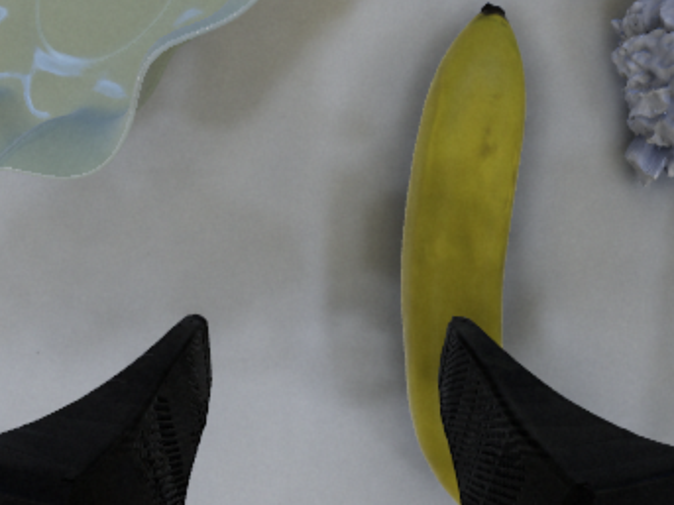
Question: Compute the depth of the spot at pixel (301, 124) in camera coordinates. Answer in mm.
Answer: 178 mm

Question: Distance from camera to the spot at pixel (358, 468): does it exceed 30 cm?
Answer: no

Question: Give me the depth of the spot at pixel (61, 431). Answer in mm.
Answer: 62 mm

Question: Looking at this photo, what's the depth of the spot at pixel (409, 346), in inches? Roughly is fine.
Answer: 6 in

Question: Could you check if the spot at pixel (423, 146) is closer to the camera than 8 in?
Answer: yes

